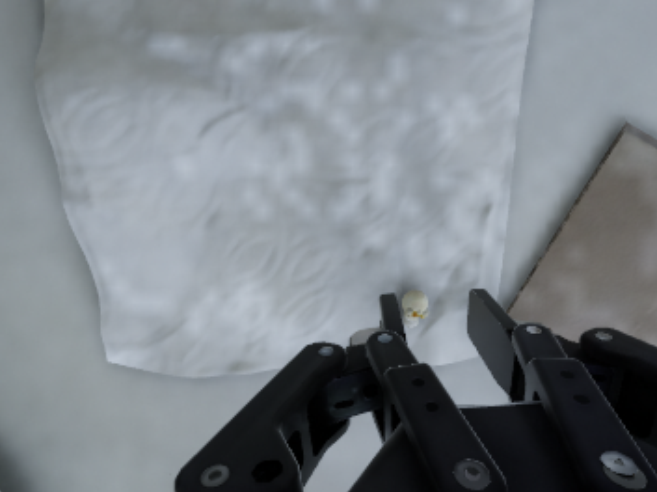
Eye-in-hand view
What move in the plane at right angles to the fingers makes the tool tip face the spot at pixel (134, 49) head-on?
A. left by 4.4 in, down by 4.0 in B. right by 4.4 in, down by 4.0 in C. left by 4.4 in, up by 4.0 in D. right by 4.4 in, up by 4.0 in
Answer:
C
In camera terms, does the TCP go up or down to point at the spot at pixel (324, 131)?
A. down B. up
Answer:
B
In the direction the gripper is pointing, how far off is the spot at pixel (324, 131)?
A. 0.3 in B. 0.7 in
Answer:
B
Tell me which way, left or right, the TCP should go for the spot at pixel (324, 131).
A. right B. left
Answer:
B
